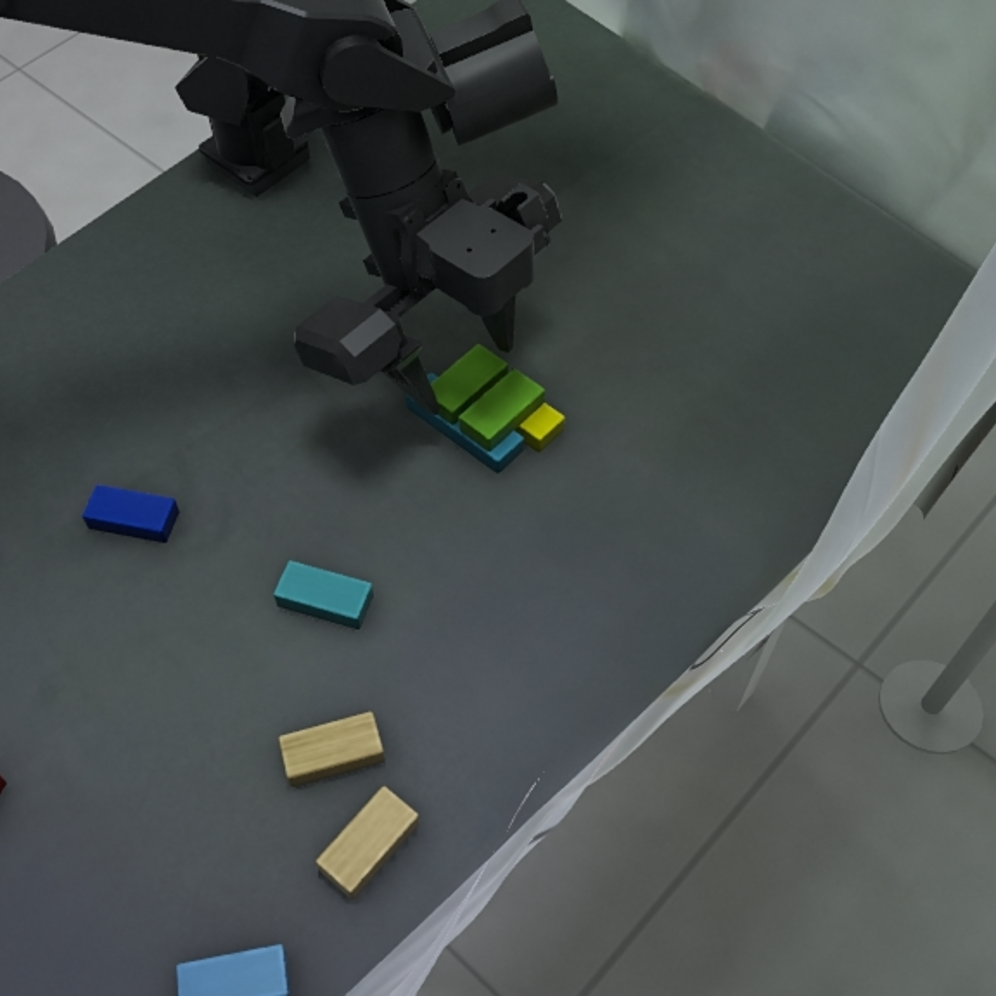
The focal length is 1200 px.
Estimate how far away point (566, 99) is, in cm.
99.4
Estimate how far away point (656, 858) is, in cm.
138.1
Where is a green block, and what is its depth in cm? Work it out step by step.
Position in the image: (495, 424)
Endpoints: (470, 438), (532, 382)
Apparent size = sqrt((532 - 470)^2 + (438 - 382)^2) = 84 px
Real size ≈ 5.6 cm
Depth = focal length * real size / apparent size = 1200 * 5.6 / 84 = 80.0 cm
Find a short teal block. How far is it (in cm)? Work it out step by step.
Position in the image: (334, 595)
Endpoints: (278, 581), (368, 607)
Apparent size = sqrt((368 - 278)^2 + (607 - 581)^2) = 94 px
Real size ≈ 5.8 cm
Depth = focal length * real size / apparent size = 1200 * 5.8 / 94 = 74.0 cm
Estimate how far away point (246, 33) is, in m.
0.593
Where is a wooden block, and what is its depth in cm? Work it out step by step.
Position in the image: (317, 747)
Endpoints: (283, 762), (378, 736)
Apparent size = sqrt((378 - 283)^2 + (762 - 736)^2) = 98 px
Real size ≈ 5.5 cm
Depth = focal length * real size / apparent size = 1200 * 5.5 / 98 = 67.3 cm
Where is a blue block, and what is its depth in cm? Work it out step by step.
Position in the image: (114, 517)
Endpoints: (86, 505), (176, 522)
Apparent size = sqrt((176 - 86)^2 + (522 - 505)^2) = 92 px
Real size ≈ 5.9 cm
Depth = focal length * real size / apparent size = 1200 * 5.9 / 92 = 77.0 cm
